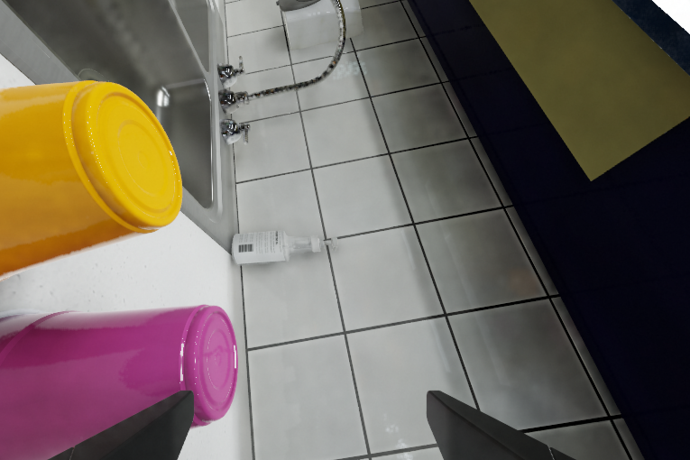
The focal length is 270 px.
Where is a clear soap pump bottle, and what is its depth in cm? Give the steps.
Pixel: (276, 240)
Edges: (231, 250), (338, 241)
Apparent span = sqrt((338 - 231)^2 + (250 - 241)^2) = 107 px
Physical span ≈ 21.8 cm
Distance = focal length * physical span / apparent span = 270 * 21.8 / 107 = 55.0 cm
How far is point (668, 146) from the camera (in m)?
0.329
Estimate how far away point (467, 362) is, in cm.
49.8
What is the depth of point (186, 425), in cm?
8.6
